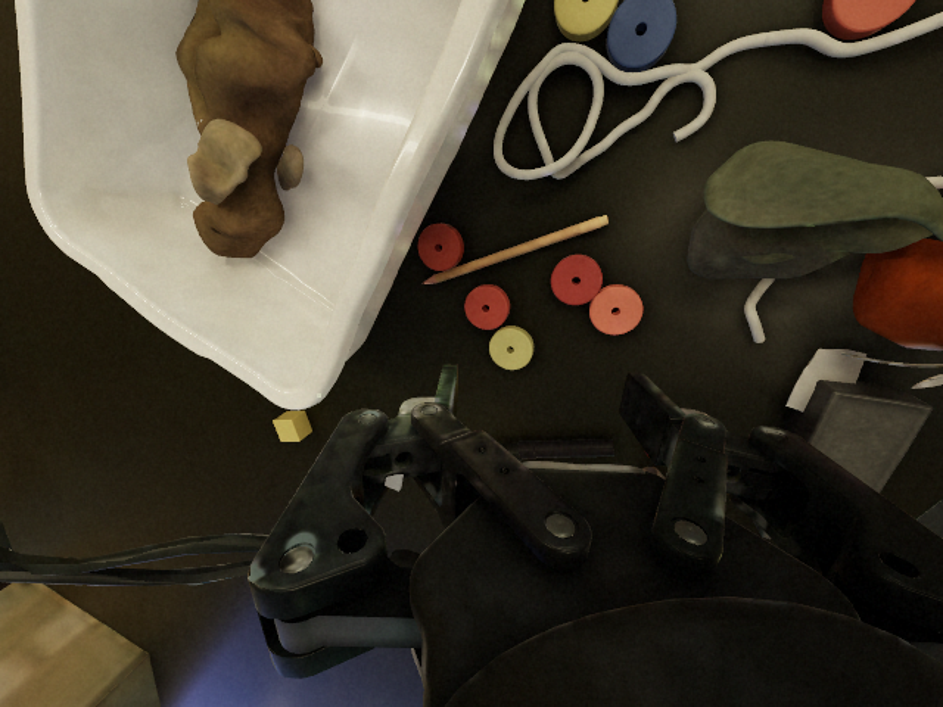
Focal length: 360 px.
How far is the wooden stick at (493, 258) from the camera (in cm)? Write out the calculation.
Actual size ≈ 15.0 cm
Endpoints: (423, 284), (606, 219)
Apparent size = √((606 − 423)² + (284 − 219)²) = 194 px
Depth = focal length × actual size / apparent size = 360 × 15.0 / 194 = 27.8 cm
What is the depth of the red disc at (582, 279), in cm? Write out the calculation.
Actual size ≈ 3.7 cm
Endpoints: (551, 279), (602, 279)
Apparent size = 602 − 551 = 51 px
Depth = focal length × actual size / apparent size = 360 × 3.7 / 51 = 26.1 cm
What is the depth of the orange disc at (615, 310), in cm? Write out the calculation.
Actual size ≈ 3.7 cm
Endpoints: (615, 284), (615, 334)
Apparent size = 334 − 284 = 50 px
Depth = focal length × actual size / apparent size = 360 × 3.7 / 50 = 26.6 cm
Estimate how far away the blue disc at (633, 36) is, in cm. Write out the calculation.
Actual size ≈ 3.6 cm
Endpoints: (607, 36), (673, 36)
Apparent size = 673 − 607 = 66 px
Depth = focal length × actual size / apparent size = 360 × 3.6 / 66 = 19.6 cm
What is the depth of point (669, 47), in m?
0.214
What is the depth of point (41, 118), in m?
0.244
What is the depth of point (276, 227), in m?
0.303
